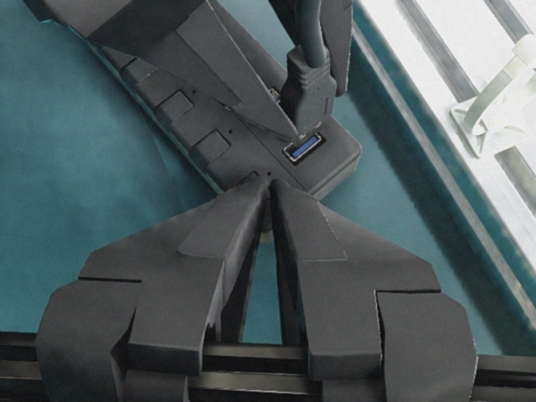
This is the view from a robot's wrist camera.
Straight-line range from the fingertips to the point at 447,251: 7.5 centimeters.
In the left-right direction, the point at 460,270 is displaced from the claw by 6.9 centimeters to the right.
The gap between the jaw tips and the point at 511,143 is about 8.1 centimeters.
In the gripper's forward direction, the gap from the tips to the point at 460,270 measures 0.9 centimeters.
